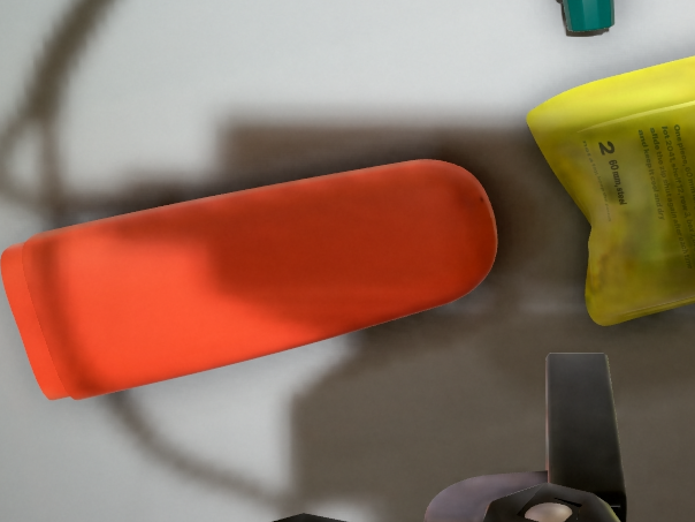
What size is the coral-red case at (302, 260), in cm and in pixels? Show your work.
Physical size ≈ 12.0 cm
Edges: (17, 325), (494, 218)
Apparent size = sqrt((494 - 17)^2 + (325 - 218)^2) = 489 px
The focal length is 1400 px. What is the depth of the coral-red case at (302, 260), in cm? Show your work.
Depth = focal length * physical size / apparent size = 1400 * 12.0 / 489 = 34.4 cm
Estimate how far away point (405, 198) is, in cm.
33.2
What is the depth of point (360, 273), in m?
0.335
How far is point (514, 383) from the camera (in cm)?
36.1
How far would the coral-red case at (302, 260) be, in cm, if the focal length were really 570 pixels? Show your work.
Depth = focal length * physical size / apparent size = 570 * 12.0 / 489 = 14.0 cm
